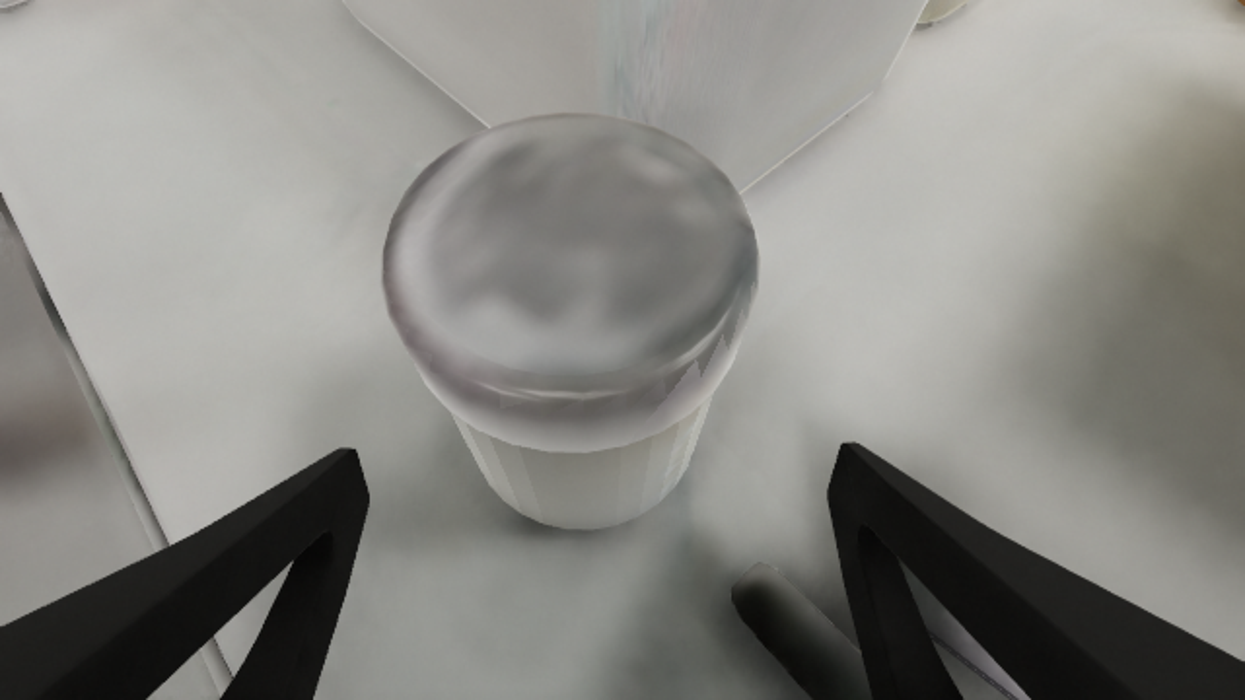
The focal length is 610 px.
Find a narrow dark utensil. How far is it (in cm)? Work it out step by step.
Position in the image: (761, 599)
Edge pixels: (780, 662), (827, 618)
Span in pixels = sqrt((827 - 780)^2 + (662 - 618)^2) = 64 px
True span ≈ 1.4 cm
Distance from the camera = focal length * true span / span in pixels = 610 * 1.4 / 64 = 13.3 cm
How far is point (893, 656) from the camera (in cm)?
9.3
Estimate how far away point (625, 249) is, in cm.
9.5
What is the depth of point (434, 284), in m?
0.09
